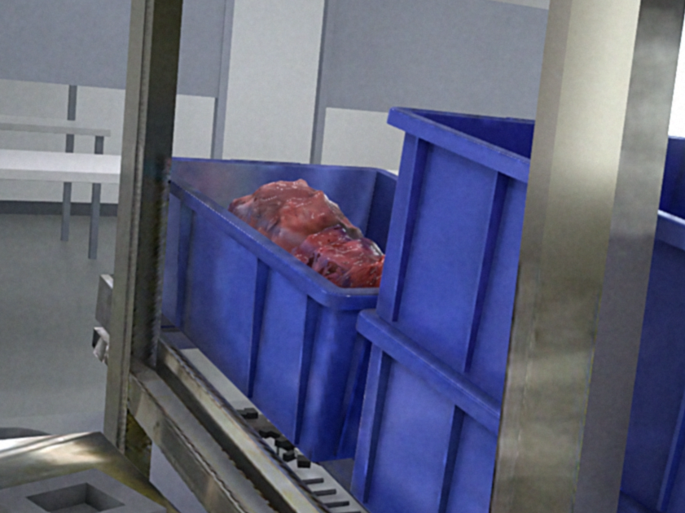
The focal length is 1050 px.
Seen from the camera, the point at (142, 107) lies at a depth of 111cm.
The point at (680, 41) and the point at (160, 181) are 68cm apart.
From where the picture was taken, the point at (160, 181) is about 112cm away.
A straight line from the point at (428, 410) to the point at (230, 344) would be 33cm long.
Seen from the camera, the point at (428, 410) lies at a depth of 81cm.
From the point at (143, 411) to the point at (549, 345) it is 63cm.
